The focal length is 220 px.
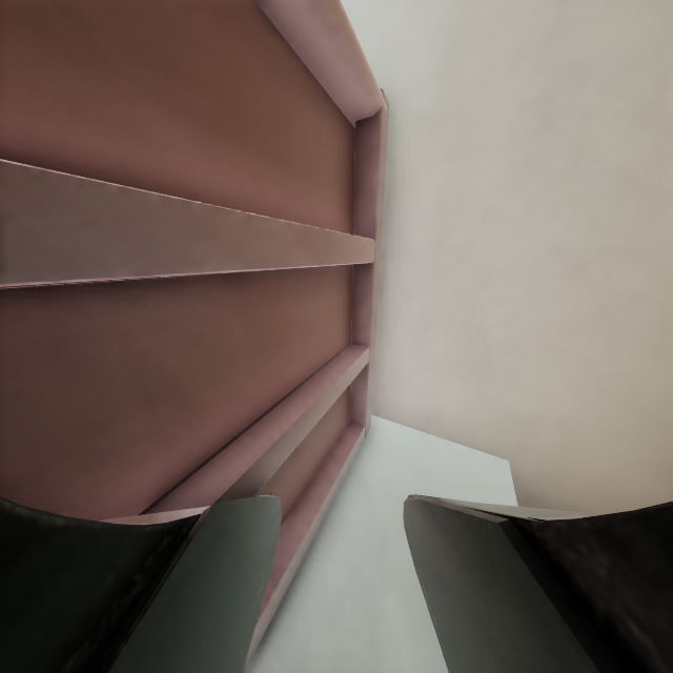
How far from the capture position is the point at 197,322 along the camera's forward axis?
6.7 cm

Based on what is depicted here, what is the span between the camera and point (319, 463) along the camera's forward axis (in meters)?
0.161

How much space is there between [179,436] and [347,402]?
0.144 m

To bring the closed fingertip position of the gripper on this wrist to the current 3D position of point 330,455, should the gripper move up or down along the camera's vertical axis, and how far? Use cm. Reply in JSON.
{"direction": "down", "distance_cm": 3.3}

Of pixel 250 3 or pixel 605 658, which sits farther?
pixel 250 3

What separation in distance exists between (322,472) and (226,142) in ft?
0.585

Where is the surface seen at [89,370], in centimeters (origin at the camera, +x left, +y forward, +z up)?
(5.3, 4.8, -0.7)

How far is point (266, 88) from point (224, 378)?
100 mm

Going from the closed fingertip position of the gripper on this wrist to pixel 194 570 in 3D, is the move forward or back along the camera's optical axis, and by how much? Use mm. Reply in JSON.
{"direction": "back", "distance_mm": 48}

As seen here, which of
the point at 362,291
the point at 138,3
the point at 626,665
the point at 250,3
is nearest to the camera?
the point at 626,665

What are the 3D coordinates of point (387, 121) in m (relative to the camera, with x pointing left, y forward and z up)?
(-0.031, 0.136, 0.131)

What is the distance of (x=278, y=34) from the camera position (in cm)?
7.7

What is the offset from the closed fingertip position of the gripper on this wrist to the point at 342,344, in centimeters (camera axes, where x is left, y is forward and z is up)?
(-0.3, 8.5, 5.1)

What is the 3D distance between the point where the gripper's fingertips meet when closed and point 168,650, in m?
0.060

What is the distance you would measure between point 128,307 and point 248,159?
6.0 cm

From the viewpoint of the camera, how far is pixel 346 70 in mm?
96

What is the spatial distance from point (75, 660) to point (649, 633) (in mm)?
53

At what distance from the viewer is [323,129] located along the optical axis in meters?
0.108

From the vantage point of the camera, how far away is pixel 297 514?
0.130 m

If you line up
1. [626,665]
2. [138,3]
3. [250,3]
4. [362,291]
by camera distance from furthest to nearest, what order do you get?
[362,291] > [250,3] > [138,3] > [626,665]

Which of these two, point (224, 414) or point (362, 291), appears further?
point (362, 291)

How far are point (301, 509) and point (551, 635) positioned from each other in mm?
135

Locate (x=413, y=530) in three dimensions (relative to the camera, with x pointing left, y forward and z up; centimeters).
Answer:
(-2.5, 7.2, -6.3)

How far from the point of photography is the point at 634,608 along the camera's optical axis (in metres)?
0.021

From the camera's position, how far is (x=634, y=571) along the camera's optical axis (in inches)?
0.81

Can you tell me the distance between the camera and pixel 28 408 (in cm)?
4.1
